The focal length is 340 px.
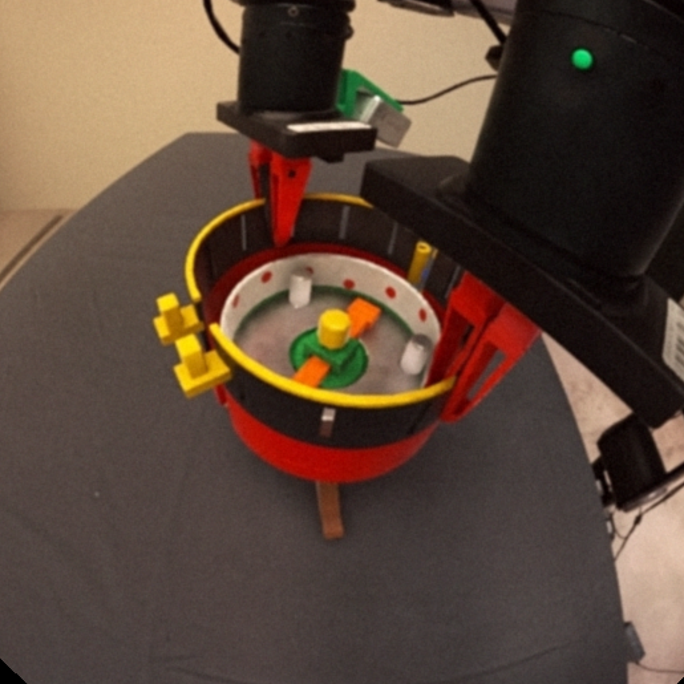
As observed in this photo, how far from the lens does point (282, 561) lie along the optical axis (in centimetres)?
23.6

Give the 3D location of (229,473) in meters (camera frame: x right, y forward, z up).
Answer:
(-0.101, 0.280, -0.119)

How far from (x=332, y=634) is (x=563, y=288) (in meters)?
0.282

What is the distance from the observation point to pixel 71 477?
0.238m

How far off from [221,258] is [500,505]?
0.324 m

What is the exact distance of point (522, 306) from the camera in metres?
0.071

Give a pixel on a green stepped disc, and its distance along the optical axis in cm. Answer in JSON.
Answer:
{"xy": [347, 368], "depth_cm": 21.2}

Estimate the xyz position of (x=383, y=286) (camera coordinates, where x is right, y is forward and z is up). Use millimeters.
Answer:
(29, 238, 39)

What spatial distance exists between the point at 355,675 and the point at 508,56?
346mm

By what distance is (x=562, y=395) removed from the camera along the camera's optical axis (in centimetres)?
38.4

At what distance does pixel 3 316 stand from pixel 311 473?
1.742 feet

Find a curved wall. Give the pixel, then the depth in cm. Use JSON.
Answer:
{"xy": [361, 441], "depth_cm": 13.5}

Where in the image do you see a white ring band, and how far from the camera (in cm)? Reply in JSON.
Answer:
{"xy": [268, 286], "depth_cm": 22.8}

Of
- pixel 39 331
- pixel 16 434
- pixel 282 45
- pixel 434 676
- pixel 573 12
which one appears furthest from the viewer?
pixel 39 331

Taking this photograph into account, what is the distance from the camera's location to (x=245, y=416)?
15.1 cm

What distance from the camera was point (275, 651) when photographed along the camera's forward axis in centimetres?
18.3

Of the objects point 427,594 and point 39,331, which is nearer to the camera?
point 427,594

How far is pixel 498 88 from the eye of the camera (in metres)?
0.055

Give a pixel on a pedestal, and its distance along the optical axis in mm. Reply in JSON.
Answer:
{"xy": [326, 509], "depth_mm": 255}

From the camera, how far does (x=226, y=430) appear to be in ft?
1.008
